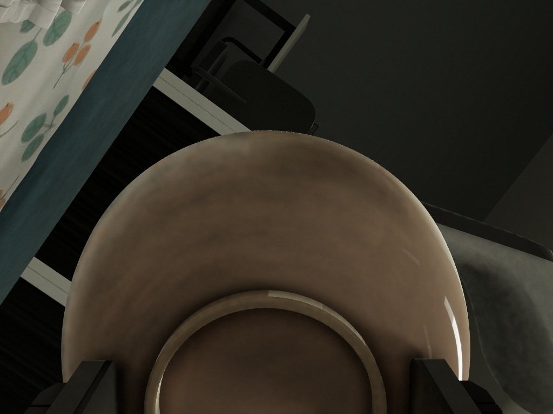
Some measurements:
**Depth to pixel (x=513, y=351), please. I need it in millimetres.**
Estimated at 508 mm.

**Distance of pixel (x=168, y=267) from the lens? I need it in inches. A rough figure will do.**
I'd estimate 6 in.

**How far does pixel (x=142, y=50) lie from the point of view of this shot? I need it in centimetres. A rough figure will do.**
Approximately 73 cm.

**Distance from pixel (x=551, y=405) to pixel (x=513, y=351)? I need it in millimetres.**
roughly 49 mm

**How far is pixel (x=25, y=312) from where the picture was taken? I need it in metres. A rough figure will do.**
It's about 1.45 m away.

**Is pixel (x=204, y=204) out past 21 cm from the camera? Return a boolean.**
False

